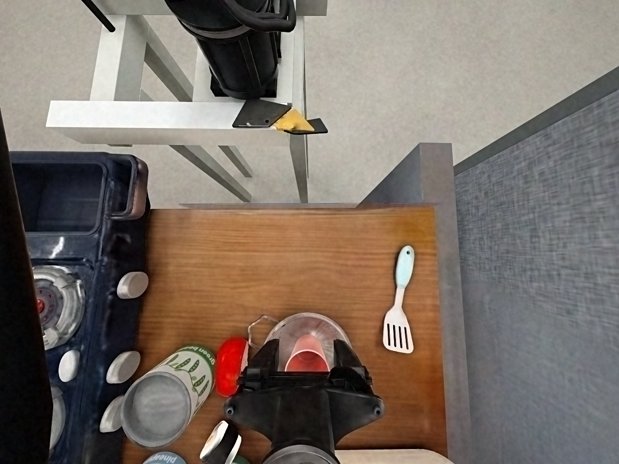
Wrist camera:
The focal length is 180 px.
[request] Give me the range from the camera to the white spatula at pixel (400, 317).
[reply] about 226 mm
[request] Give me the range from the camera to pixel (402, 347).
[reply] about 209 mm
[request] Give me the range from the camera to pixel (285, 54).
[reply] about 261 mm
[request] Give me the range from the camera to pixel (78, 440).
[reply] about 175 mm
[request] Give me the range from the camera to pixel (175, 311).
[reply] about 232 mm
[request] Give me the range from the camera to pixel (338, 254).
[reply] about 238 mm
